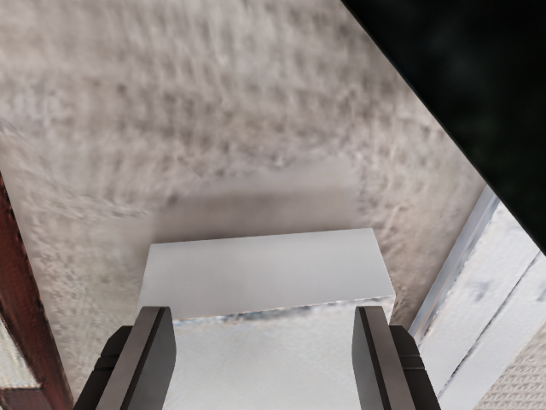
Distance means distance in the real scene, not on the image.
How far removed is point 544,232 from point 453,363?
21.8 cm

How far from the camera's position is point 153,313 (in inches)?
4.67

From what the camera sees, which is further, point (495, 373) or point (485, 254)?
point (495, 373)

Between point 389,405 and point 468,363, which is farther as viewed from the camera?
point 468,363

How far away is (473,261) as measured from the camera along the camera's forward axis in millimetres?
181

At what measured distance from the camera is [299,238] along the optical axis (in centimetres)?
18.0

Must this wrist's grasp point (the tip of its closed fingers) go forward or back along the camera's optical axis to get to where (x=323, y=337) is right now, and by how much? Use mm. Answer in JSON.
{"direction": "forward", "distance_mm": 42}

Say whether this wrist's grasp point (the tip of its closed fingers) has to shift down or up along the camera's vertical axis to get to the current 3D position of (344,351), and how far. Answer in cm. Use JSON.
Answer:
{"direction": "down", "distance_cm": 2.0}

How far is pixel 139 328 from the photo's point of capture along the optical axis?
0.373ft

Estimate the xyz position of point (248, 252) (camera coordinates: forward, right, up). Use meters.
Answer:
(0.175, -0.010, -0.019)

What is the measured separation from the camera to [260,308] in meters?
0.154

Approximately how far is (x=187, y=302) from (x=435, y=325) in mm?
121

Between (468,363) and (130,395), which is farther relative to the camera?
(468,363)

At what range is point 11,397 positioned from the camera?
8.70 inches

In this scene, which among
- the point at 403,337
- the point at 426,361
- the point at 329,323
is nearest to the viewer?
the point at 403,337

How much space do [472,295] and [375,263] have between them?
0.060 m

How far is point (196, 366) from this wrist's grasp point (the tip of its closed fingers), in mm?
57

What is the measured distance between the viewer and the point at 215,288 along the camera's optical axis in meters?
0.161

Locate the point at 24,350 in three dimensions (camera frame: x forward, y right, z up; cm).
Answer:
(19.6, -10.9, -6.4)

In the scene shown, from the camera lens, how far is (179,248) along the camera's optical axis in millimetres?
178

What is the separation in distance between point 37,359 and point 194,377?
3.34 inches

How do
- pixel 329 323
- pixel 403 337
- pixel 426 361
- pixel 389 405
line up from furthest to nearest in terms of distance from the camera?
pixel 426 361 → pixel 329 323 → pixel 403 337 → pixel 389 405

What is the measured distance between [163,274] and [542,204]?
5.76 inches

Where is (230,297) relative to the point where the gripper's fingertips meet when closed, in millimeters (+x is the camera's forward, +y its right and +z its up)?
(33, -12, 5)

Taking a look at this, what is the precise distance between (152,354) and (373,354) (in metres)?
0.054

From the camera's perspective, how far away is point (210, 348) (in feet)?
0.534

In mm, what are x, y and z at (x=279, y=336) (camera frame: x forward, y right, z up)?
(163, 2, -49)
